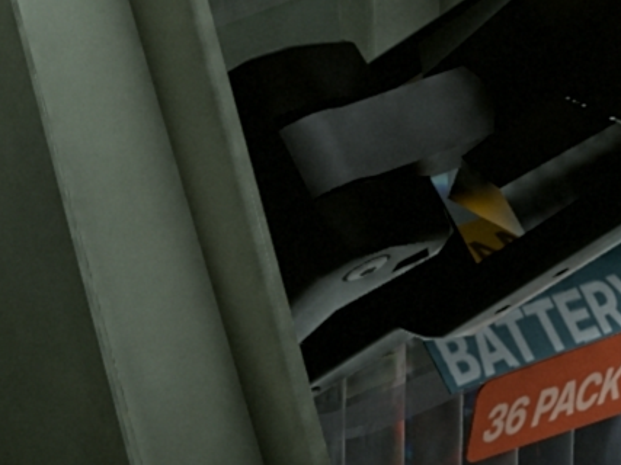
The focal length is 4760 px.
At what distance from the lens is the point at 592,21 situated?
54.3cm

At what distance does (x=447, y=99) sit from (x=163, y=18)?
59 millimetres

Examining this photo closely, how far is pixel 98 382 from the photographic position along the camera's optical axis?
507 mm

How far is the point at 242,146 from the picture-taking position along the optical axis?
507mm

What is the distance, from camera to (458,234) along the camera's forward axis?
0.599m

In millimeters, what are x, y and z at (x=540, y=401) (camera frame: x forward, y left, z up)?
(633, -30, -22)

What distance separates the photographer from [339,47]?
0.558 m

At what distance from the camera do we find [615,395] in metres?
0.644

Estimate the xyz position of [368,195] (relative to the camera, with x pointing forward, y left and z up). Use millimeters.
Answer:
(546, -7, 4)

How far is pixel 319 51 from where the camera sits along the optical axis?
0.554m

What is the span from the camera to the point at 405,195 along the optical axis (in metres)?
0.551

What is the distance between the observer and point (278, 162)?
54.5 centimetres

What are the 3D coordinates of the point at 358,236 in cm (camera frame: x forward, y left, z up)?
(54.3, -0.5, 0.0)
